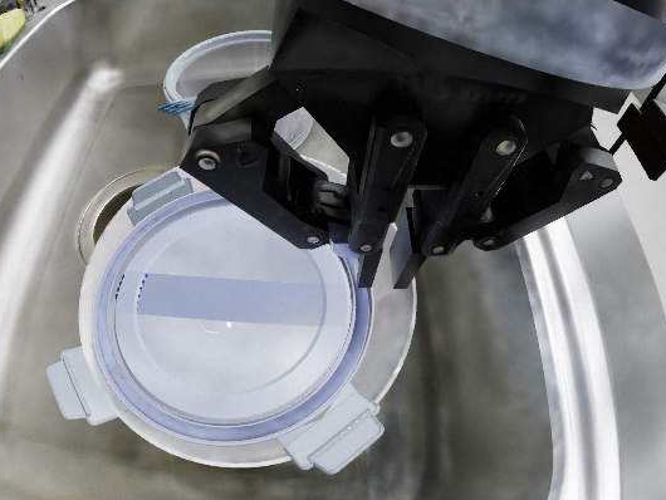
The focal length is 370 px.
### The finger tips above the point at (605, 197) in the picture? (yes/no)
no

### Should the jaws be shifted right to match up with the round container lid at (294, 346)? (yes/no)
no

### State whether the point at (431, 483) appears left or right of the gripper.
right

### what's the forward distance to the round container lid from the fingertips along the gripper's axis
approximately 15 millimetres

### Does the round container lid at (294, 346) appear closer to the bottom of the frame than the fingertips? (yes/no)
yes

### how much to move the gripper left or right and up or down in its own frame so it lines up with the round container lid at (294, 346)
left by 41 millimetres; down by 32 millimetres

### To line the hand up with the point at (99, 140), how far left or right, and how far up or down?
left by 261 millimetres; up by 201 millimetres

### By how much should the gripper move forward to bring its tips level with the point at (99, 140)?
approximately 88 millimetres

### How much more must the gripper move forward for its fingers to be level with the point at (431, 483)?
approximately 66 millimetres

